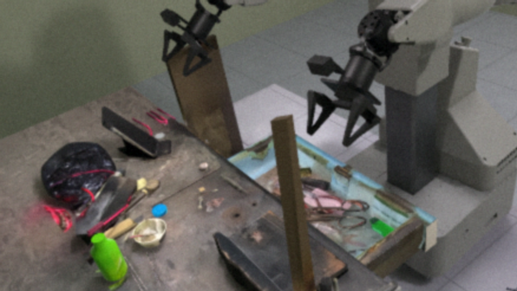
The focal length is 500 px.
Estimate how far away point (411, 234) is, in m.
0.974
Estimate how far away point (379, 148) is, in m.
1.920
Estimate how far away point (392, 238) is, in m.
0.961
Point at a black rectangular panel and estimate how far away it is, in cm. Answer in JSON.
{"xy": [150, 149], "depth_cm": 122.6}
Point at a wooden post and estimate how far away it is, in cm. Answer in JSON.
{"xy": [303, 276], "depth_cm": 63.2}
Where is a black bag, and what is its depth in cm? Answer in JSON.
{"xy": [80, 152], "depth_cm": 122.1}
